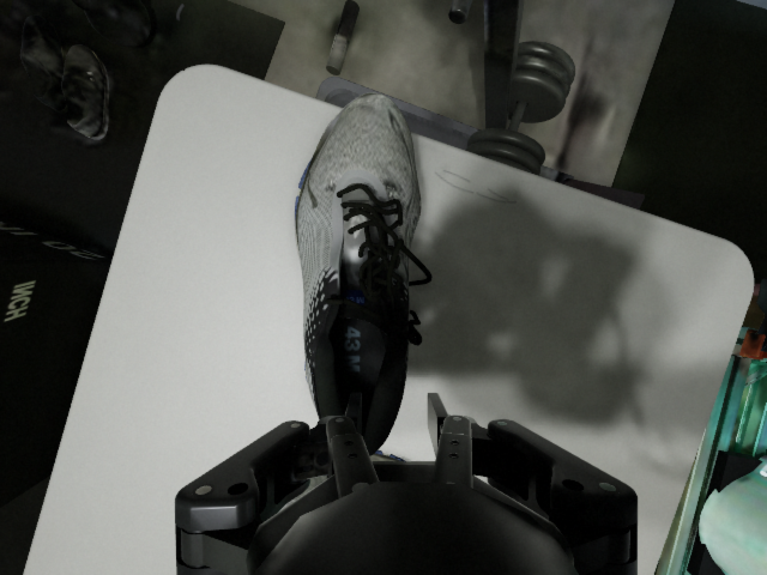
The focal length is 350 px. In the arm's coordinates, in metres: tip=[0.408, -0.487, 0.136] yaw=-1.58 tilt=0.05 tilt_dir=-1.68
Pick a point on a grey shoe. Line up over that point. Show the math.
Grey shoe: pixel (357, 176)
Spot straight below the gripper: (389, 384)
Gap right in the image ≈ -0.022 m
Gap up in the image ≈ 0.151 m
Image right, in the arm's axes = (cos(yaw), sin(yaw)) = (cos(-1.58), sin(-1.58)) = (-0.009, -1.000)
Image up, in the arm's axes = (-sin(yaw), cos(yaw)) = (1.000, -0.009)
Move = gap right · image right + gap up · image up = -0.022 · (-0.009, -1.000) + 0.151 · (1.000, -0.009) = (0.151, 0.021) m
New position = tip + move = (0.408, -0.487) + (0.151, 0.021) = (0.559, -0.466) m
Length of the move = √(0.151² + 0.021²) = 0.152 m
Lined up already (within 0.02 m)? 0.152 ≥ 0.02, so no
